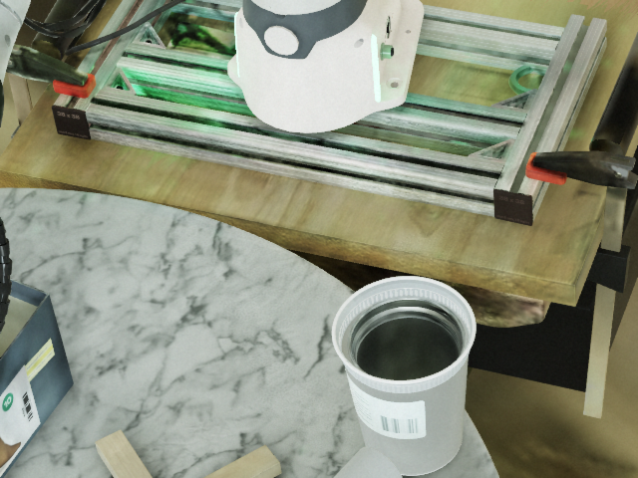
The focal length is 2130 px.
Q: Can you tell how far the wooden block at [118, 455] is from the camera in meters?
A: Around 1.81 m.
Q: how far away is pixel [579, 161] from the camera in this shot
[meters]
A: Around 1.99 m.
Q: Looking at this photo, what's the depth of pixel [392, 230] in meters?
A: Around 2.04 m.
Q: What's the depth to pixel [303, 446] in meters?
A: Around 1.82 m.
